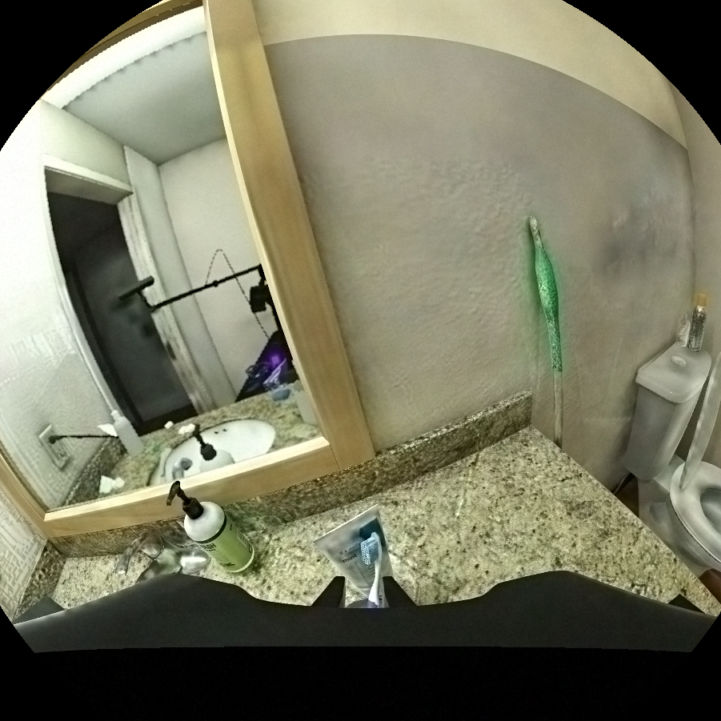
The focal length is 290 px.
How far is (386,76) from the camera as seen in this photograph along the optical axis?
0.26m

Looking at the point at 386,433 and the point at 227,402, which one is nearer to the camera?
the point at 227,402

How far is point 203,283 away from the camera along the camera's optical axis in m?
0.31

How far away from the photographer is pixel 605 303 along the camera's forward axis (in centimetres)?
47.8

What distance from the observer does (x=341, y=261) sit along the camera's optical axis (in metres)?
0.34

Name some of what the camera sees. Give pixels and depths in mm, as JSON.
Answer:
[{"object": "mop", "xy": [544, 280], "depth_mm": 380}, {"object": "soap bottle", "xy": [226, 534], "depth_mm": 337}, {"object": "toothbrush", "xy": [370, 546], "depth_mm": 202}]

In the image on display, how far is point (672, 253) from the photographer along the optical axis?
506 millimetres

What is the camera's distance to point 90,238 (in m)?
0.24

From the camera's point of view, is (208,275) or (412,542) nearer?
(208,275)

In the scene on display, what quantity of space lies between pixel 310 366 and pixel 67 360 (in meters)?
0.37

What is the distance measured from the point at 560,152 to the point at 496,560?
65.5 cm

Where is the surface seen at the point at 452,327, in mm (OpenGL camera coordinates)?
(132, 48, -408)

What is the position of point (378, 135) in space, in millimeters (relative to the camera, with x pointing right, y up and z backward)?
(22, 280, -292)

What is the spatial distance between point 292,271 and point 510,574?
1.506 ft

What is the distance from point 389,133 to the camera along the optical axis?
0.962ft

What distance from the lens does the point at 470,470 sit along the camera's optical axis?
1.501 feet

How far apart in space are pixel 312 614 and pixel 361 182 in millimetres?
376
